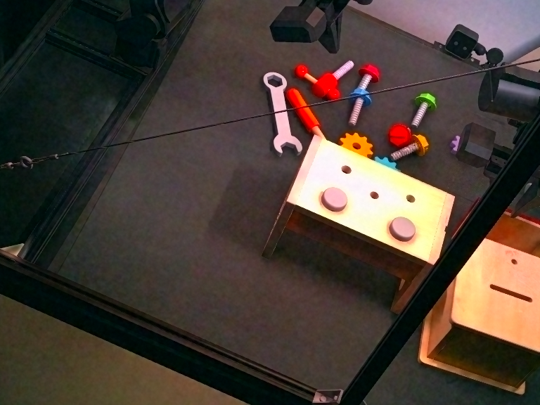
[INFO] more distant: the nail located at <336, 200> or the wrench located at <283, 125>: the wrench
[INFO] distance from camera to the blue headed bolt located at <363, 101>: 155 cm
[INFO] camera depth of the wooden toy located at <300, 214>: 126 cm
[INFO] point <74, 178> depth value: 132 cm
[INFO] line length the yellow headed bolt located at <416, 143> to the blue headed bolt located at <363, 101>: 11 cm
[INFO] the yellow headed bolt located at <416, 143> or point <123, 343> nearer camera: point <123, 343>
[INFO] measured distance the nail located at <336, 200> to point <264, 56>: 41 cm
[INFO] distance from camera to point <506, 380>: 130 cm
